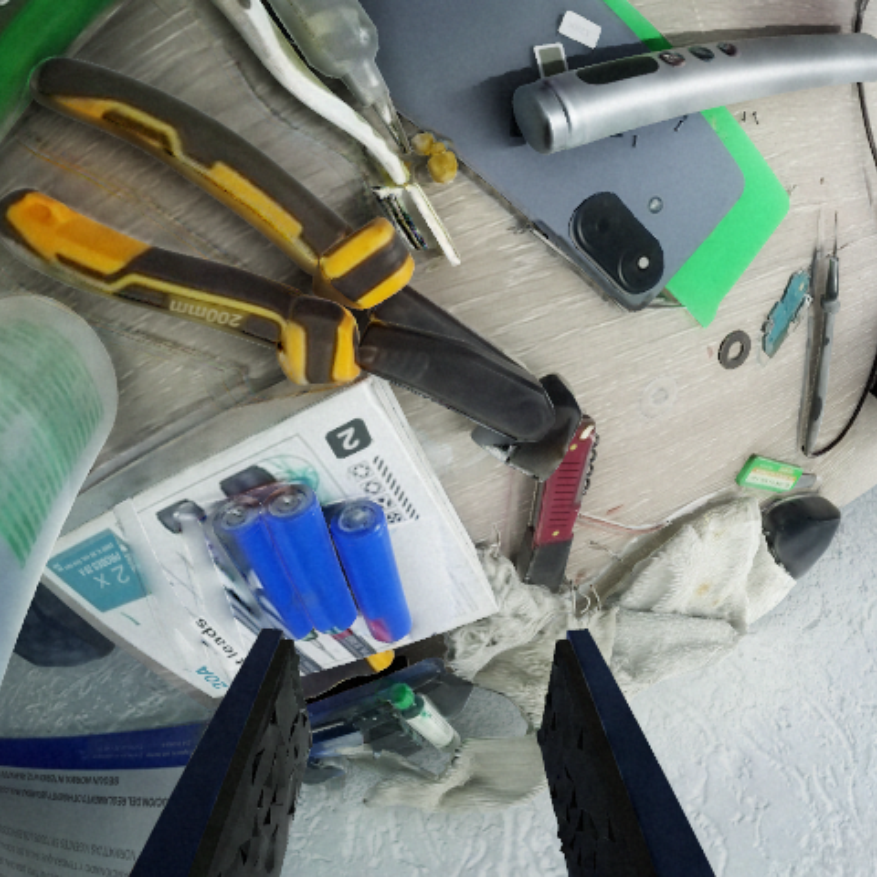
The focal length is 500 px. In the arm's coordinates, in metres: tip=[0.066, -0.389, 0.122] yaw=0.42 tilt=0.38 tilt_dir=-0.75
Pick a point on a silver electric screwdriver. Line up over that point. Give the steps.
Silver electric screwdriver: pixel (764, 72)
Spot straight below the gripper: (381, 418)
Offset right in the picture: about 0.122 m
Offset up in the picture: about 0.118 m
Picture right, in the arm's axes = (cos(yaw), sin(yaw)) = (cos(0.42), sin(0.42)) = (0.913, 0.408)
Picture up, in the arm's axes = (-sin(yaw), cos(yaw)) = (-0.408, 0.913)
Move = offset right * picture right + offset up * picture up = 0.122 * (0.913, 0.408) + 0.118 * (-0.408, 0.913) = (0.063, 0.158) m
Target = tip + move = (0.066, -0.389) + (0.063, 0.158) = (0.129, -0.231) m
Length of the move = sqrt(0.063^2 + 0.158^2) = 0.170 m
Lined up already (within 0.02 m)? 0.170 >= 0.02, so no
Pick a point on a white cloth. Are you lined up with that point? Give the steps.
White cloth: pixel (735, 576)
Spot straight below the gripper: (381, 418)
Offset right in the picture: about 0.193 m
Offset up in the picture: about -0.124 m
Picture right, in the arm's axes = (cos(yaw), sin(yaw)) = (cos(0.42), sin(0.42)) = (0.913, 0.408)
Picture up, in the arm's axes = (-sin(yaw), cos(yaw)) = (-0.408, 0.913)
Move = offset right * picture right + offset up * picture up = 0.193 * (0.913, 0.408) + (-0.124) * (-0.408, 0.913) = (0.227, -0.034) m
Target = tip + move = (0.066, -0.389) + (0.227, -0.034) = (0.293, -0.423) m
Length of the move = sqrt(0.227^2 + (-0.034)^2) = 0.230 m
Lined up (within 0.02 m)? 0.230 >= 0.02, so no
